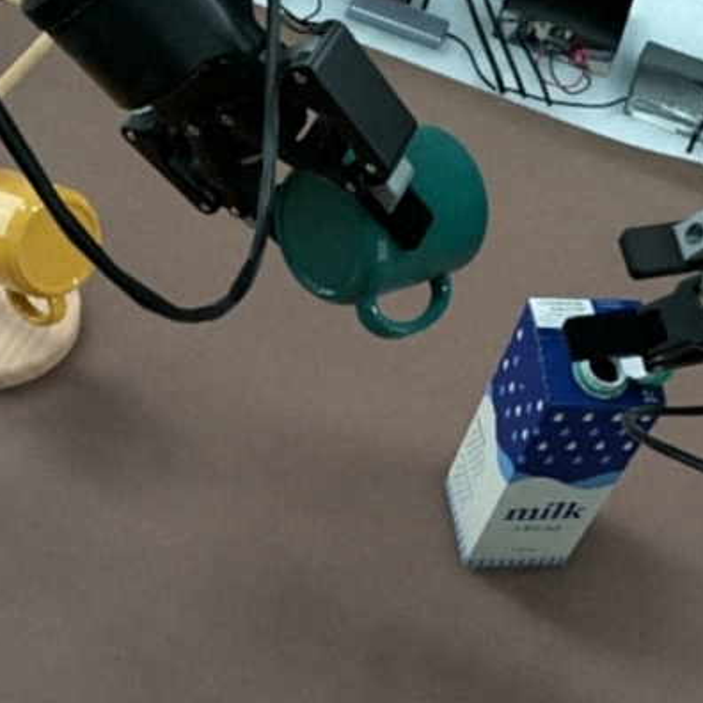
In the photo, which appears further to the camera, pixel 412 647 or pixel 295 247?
pixel 412 647

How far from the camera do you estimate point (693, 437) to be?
0.94m

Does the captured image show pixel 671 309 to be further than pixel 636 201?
No

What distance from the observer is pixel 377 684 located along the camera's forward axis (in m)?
0.76

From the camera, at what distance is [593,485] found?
762 mm

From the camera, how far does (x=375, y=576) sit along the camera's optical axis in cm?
80.9

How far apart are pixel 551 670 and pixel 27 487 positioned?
1.203 ft

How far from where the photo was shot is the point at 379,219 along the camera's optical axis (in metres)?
0.51

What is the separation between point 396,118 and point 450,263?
10.1cm

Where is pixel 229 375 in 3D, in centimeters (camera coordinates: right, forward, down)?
(-9.0, 89.3, 1.8)

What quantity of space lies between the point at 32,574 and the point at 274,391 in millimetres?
224

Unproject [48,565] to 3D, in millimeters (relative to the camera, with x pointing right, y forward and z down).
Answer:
(-194, 768, 137)

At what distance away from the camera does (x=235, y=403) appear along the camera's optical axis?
87.7 centimetres

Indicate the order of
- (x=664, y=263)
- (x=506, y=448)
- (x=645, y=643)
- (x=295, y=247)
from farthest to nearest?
(x=645, y=643) > (x=506, y=448) > (x=295, y=247) > (x=664, y=263)

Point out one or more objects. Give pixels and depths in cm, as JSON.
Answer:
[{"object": "grey hub", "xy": [405, 22], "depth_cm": 120.2}]

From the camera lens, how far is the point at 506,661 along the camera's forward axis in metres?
0.79

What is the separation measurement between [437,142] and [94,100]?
585 mm

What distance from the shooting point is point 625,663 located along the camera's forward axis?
0.80m
